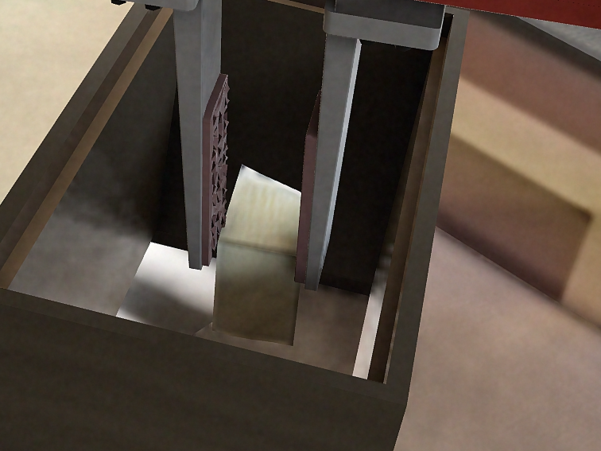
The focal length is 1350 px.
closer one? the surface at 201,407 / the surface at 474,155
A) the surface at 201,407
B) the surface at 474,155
A
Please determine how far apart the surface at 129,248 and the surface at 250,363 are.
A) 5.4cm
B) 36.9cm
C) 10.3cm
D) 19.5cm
D
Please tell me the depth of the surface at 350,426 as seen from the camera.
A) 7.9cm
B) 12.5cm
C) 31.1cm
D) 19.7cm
C
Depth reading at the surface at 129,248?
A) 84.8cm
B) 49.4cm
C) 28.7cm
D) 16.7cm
B
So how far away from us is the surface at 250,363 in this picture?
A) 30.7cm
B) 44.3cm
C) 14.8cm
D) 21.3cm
A
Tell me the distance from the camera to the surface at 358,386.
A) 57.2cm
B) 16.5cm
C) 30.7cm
C
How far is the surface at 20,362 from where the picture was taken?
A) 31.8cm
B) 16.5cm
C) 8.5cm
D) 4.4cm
A
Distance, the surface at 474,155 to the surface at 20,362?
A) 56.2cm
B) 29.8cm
B
